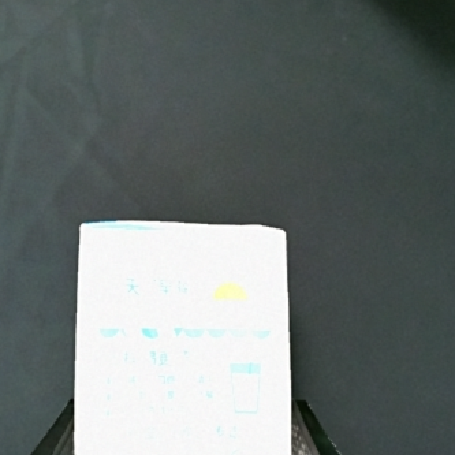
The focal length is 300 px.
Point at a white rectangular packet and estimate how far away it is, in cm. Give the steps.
Location: (168, 399)
Endpoints: (76, 368), (289, 368)
Apparent size = 289 - 76 = 213 px
Physical size ~ 6.2 cm
Depth = focal length * physical size / apparent size = 300 * 6.2 / 213 = 8.7 cm
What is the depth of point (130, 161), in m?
0.189
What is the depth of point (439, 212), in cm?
18.1
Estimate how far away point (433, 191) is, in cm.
18.3
